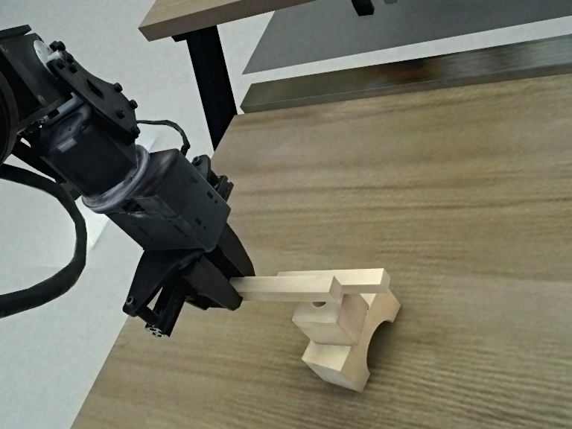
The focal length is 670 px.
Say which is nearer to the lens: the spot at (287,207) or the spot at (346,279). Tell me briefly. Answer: The spot at (346,279) is the nearer one.
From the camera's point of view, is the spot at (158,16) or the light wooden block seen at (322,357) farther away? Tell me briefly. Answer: The spot at (158,16) is further.
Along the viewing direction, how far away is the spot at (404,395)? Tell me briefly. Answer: Roughly 38.8 centimetres from the viewpoint.
